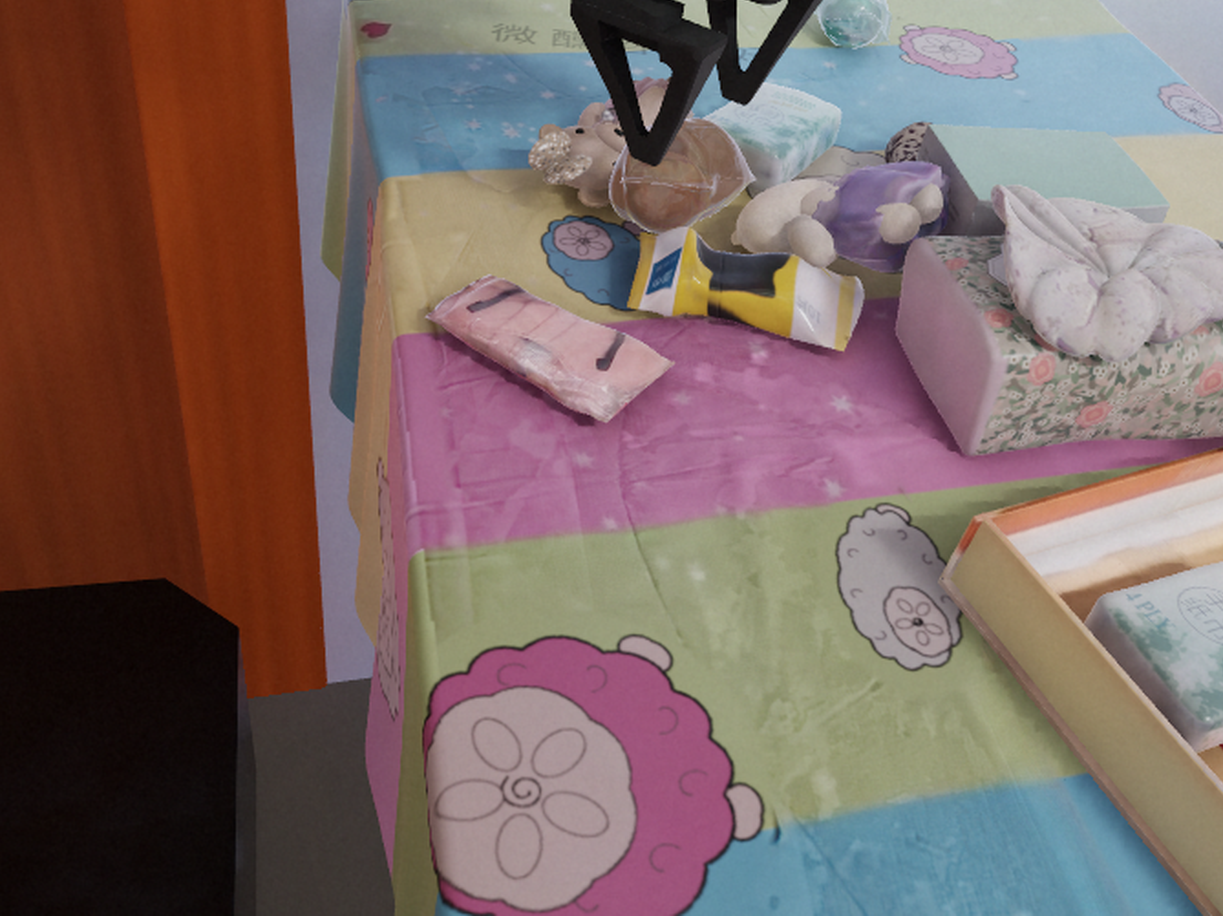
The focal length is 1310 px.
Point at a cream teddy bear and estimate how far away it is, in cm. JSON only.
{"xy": [860, 216], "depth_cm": 58.5}
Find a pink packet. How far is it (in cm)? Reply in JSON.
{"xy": [547, 348], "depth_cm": 54.8}
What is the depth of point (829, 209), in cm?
60.6
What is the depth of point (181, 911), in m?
0.898
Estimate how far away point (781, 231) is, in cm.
62.1
